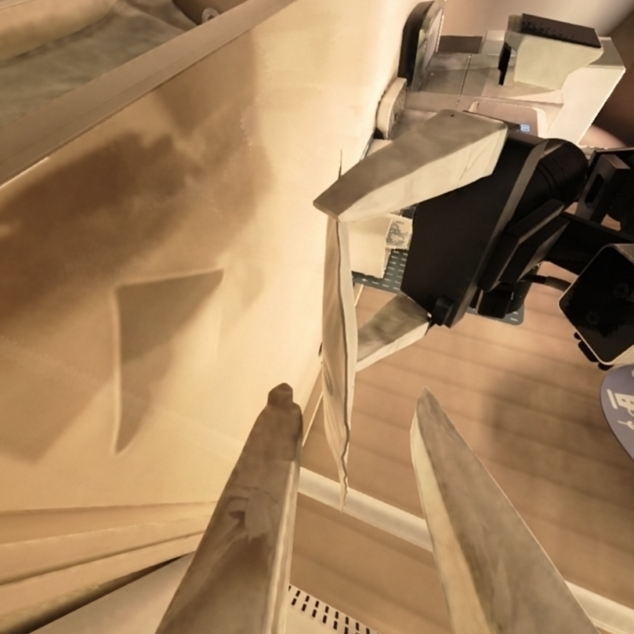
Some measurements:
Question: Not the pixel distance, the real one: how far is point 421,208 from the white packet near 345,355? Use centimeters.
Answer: 13.0cm

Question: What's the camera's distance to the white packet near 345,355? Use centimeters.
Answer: 5.5cm

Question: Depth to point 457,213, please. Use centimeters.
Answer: 13.5cm

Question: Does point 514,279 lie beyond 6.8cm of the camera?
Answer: yes

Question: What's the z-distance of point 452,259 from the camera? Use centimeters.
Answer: 15.0cm

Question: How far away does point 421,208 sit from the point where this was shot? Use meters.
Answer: 0.151m

